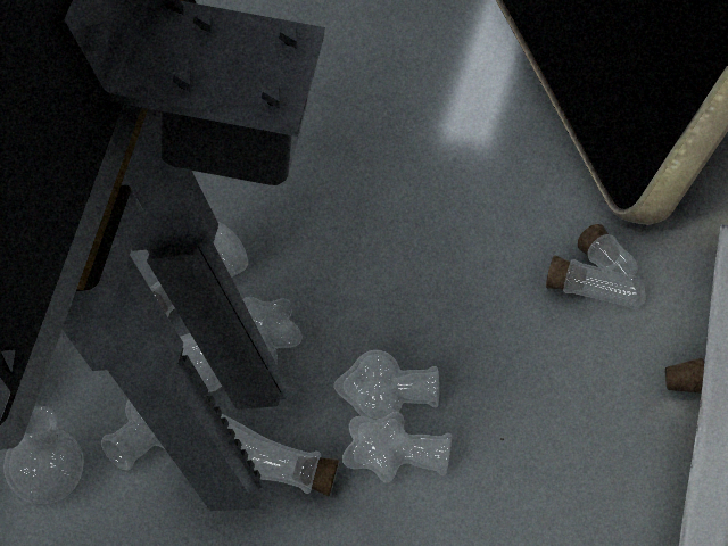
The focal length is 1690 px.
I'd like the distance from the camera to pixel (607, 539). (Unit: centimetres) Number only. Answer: 39.5
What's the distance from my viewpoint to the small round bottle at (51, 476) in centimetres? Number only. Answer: 38.8
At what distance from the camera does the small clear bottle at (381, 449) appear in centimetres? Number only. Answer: 40.0
